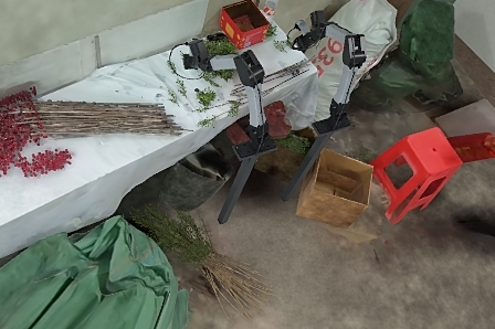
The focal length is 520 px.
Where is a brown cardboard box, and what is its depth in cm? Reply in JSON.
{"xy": [328, 198], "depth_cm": 308.4}
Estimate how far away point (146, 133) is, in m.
2.331
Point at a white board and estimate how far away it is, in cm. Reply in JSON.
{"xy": [102, 52], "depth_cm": 234.3}
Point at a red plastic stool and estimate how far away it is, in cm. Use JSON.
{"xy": [417, 147], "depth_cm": 320.0}
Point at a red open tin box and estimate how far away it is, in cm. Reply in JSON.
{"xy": [256, 35], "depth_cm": 272.1}
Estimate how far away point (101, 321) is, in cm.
213.4
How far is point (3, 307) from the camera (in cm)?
211.8
